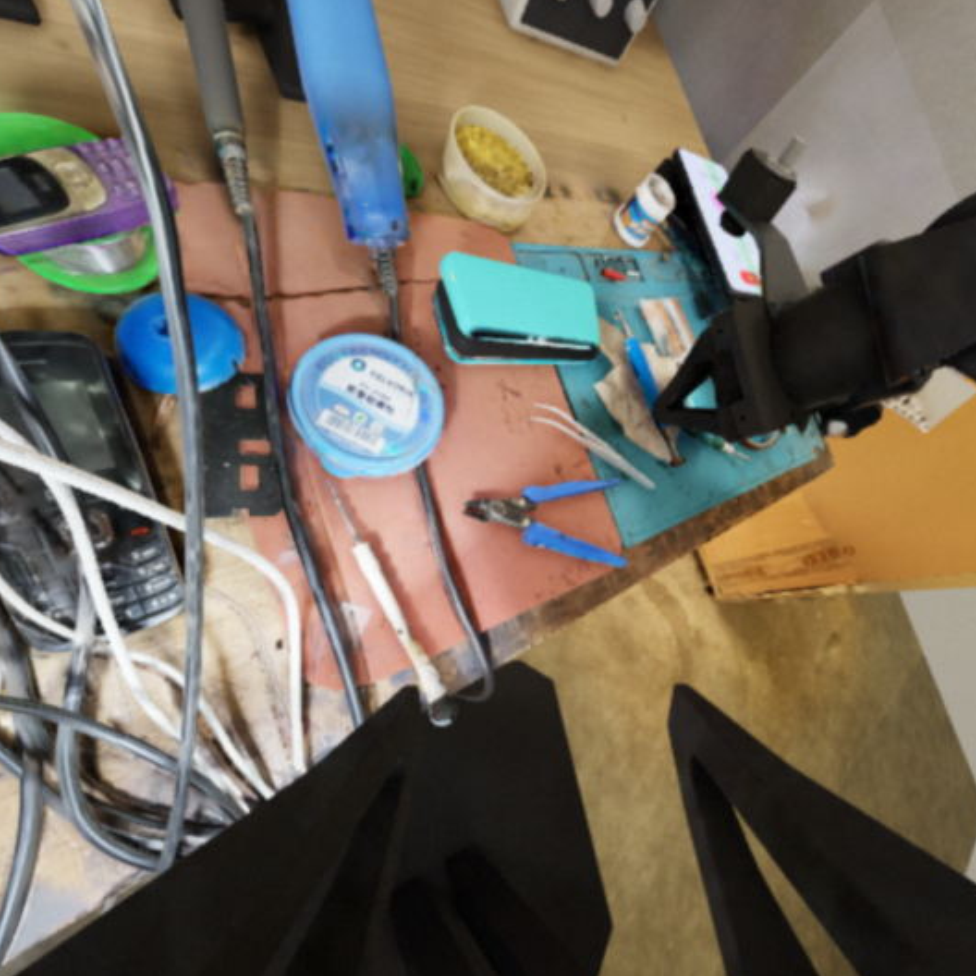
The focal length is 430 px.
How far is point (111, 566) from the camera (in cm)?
16.0
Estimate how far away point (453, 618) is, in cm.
23.2
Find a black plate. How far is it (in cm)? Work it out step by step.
Pixel: (219, 483)
Opposite edges: (237, 373), (244, 510)
Apparent size = sqrt((244 - 237)^2 + (510 - 373)^2) = 137 px
Actual size: about 6.5 cm
Depth = focal length * actual size / apparent size = 430 * 6.5 / 137 = 20.4 cm
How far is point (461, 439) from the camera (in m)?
0.256
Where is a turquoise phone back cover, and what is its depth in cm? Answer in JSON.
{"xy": [488, 302], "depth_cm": 24.6}
